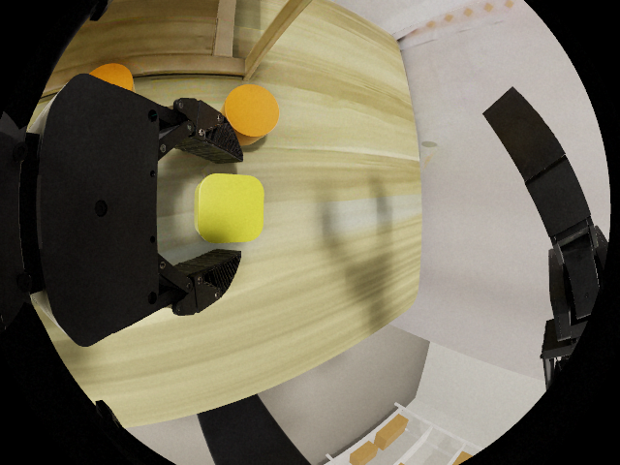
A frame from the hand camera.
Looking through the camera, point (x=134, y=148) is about 57 mm away.
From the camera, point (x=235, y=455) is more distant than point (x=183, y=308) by 131 mm.
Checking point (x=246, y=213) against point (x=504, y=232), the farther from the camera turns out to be point (x=504, y=232).
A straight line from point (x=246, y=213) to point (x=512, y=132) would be 187 mm long.
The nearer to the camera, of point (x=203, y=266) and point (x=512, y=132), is point (x=512, y=132).
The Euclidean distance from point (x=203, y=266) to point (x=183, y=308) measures 34 mm.
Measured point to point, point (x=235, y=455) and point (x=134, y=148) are 452 mm apart.
